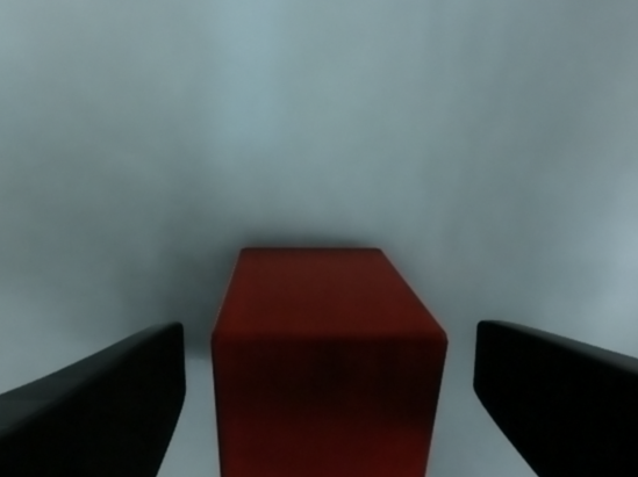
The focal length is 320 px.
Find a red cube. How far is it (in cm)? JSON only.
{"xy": [316, 361], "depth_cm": 6.7}
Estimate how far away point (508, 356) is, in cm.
7.6
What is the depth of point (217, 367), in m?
0.067
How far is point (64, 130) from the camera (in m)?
0.102
